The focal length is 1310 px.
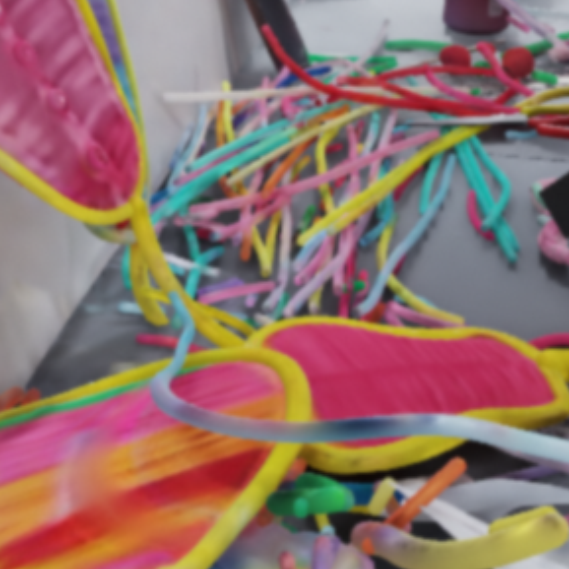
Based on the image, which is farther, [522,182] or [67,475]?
[522,182]

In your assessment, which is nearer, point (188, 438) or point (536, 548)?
point (536, 548)

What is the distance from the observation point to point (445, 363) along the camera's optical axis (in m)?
0.692

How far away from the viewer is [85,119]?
2.214 feet

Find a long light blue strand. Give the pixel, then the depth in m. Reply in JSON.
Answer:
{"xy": [505, 436], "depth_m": 0.465}

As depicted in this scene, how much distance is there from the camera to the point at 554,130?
104.0 cm

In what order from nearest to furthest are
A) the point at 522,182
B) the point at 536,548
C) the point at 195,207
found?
the point at 536,548 < the point at 195,207 < the point at 522,182

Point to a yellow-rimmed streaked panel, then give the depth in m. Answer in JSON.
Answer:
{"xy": [138, 514], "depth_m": 0.507}

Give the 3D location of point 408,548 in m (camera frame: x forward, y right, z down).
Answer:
(0.430, 0.041, 0.087)

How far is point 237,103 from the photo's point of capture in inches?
42.51

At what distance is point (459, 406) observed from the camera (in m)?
0.654

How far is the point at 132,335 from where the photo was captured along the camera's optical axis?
0.762m

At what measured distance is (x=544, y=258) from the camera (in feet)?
2.833

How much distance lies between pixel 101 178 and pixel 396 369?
0.590 feet

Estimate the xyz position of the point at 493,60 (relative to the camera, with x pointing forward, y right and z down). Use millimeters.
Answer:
(1175, 186, -199)

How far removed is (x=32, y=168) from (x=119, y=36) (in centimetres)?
17.3

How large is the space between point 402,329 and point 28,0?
26.1 cm

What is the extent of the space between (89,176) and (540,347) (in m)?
0.274

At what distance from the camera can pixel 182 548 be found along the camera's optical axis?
1.574 ft
